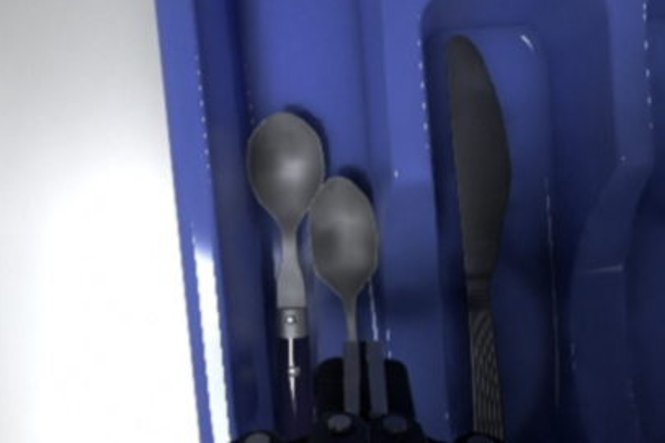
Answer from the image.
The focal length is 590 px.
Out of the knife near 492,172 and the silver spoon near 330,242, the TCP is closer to the silver spoon.
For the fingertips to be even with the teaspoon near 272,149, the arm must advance 2 inches.
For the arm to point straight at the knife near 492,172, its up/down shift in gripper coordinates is 2 inches up.
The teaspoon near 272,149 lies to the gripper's left.
